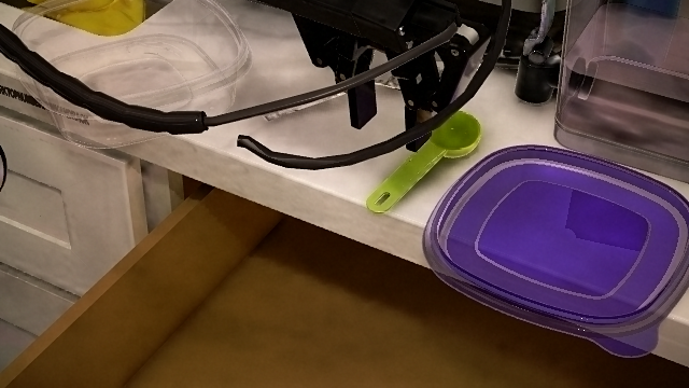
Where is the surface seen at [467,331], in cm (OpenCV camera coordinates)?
(10.6, 11.8, 103.3)

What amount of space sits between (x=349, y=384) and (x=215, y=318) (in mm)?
137

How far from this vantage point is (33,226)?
1099 mm

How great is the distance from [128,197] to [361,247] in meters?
0.232

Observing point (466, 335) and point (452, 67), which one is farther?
point (466, 335)

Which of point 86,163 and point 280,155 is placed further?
point 86,163

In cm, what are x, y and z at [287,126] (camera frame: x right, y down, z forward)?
(-4.3, -5.1, 91.4)

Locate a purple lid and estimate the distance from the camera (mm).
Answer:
[566, 259], 798 mm

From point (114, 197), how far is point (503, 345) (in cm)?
35.0

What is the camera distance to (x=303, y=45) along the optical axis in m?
1.006

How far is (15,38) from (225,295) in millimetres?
525

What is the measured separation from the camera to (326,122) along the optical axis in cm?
92.0

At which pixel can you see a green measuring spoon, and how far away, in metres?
(461, 125), 0.899 metres

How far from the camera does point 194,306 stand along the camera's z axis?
1.044 m

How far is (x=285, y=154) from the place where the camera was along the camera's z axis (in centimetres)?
54.5

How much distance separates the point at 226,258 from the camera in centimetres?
107.0

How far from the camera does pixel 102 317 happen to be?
3.006 feet

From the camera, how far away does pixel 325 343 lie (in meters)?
1.020

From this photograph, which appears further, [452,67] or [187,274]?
[187,274]
